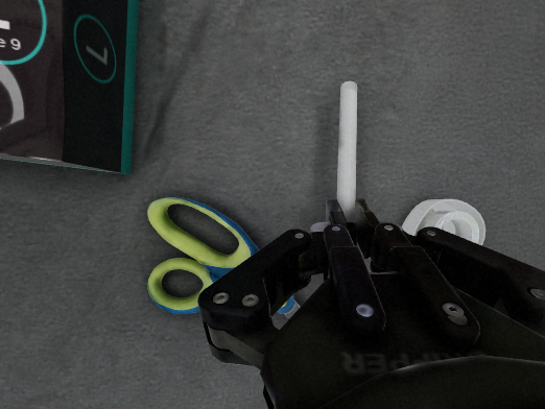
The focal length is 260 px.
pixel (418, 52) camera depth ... 8 inches
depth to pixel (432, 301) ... 3 inches
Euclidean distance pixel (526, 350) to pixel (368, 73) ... 8 inches
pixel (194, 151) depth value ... 8 inches
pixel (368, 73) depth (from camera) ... 8 inches
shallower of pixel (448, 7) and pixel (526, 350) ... pixel (526, 350)
